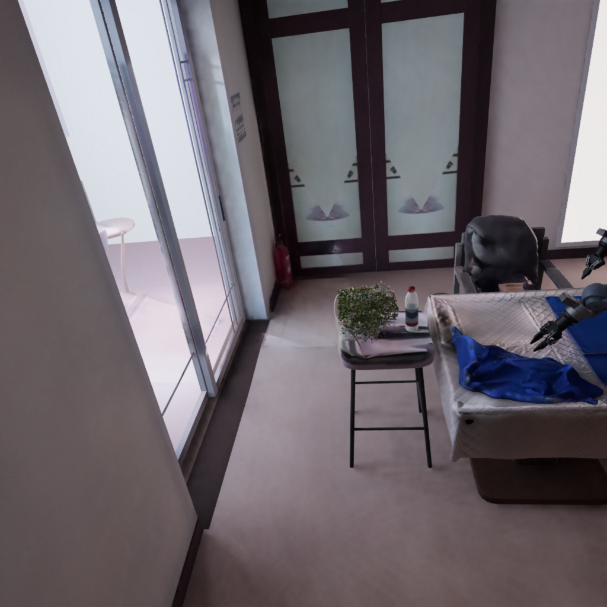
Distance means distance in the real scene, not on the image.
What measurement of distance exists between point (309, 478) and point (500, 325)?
1.251 m

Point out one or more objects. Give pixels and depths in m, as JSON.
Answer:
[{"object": "potted plant", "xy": [367, 329], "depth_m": 2.247}, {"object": "clear water bottle", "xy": [414, 311], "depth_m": 2.244}, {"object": "dark jacket", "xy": [506, 252], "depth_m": 2.838}]

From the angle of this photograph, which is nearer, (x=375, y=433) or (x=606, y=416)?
(x=606, y=416)

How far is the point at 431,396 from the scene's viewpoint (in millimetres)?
2942

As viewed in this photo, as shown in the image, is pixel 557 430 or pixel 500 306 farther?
pixel 500 306

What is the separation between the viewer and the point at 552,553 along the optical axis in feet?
6.655

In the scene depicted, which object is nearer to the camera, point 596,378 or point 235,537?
point 596,378

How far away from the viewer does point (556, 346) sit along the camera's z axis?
208.3cm

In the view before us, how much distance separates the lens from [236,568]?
2127mm

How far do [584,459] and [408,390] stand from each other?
1002 mm

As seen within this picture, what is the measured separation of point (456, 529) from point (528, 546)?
0.299 m

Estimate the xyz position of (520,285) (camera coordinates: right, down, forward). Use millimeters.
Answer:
(1273, -106, 2783)

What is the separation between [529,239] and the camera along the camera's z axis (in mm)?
2841

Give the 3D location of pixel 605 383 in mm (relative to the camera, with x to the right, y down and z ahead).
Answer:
(1175, 310, 1843)

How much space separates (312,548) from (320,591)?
195 millimetres

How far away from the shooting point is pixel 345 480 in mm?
2471

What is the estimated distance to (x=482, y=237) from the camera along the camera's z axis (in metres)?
2.863

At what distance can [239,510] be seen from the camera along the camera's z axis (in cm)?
238.4
